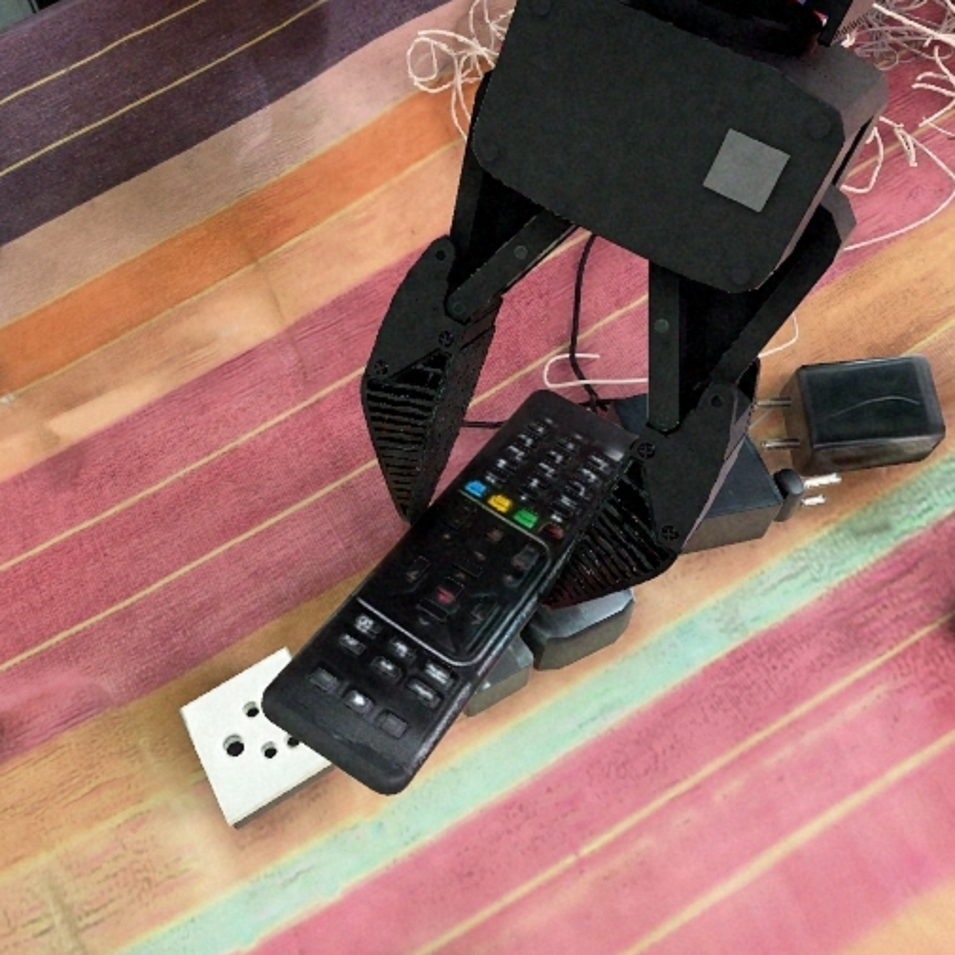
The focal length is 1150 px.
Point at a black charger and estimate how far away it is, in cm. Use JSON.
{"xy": [897, 409], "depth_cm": 46.6}
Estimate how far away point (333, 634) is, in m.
0.336
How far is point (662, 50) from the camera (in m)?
0.249
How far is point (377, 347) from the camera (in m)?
0.340
